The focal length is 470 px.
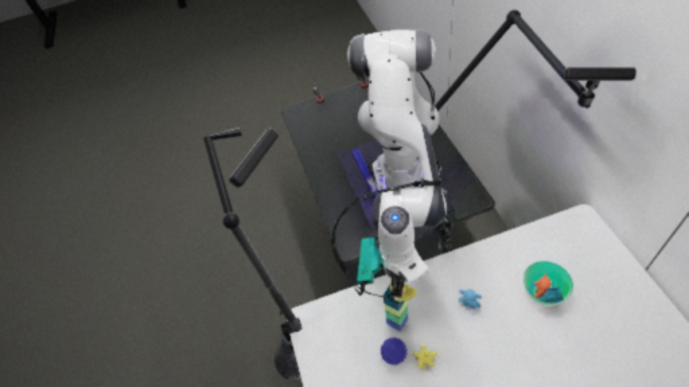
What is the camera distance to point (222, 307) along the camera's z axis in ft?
8.353

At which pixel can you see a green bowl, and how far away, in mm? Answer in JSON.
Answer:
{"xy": [567, 285], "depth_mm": 1542}

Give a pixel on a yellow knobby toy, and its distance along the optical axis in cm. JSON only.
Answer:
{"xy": [425, 359], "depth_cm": 146.0}

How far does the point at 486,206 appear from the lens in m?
1.711

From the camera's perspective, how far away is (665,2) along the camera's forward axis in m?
1.181

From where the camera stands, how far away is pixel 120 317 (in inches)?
101.96

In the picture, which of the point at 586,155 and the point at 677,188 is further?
the point at 586,155

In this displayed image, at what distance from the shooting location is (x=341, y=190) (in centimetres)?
185.0

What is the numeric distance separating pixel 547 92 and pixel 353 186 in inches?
32.65

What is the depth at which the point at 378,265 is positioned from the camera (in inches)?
48.00

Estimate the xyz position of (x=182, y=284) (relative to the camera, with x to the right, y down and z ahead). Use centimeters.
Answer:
(-91.9, 51.5, 266.8)

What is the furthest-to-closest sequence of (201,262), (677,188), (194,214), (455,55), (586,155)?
(194,214) > (201,262) > (455,55) > (586,155) > (677,188)

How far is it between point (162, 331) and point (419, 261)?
1.849 m

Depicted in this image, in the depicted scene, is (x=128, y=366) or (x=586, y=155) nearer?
(x=586, y=155)

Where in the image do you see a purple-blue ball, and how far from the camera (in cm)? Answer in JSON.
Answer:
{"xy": [389, 354], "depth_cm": 145.8}

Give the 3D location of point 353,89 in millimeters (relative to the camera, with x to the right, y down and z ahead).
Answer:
(41, -491, 2218)

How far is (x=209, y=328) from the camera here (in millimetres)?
2480

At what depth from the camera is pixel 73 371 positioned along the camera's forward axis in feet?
7.988

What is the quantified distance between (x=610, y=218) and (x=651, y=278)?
0.240 m

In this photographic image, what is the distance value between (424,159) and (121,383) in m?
2.071
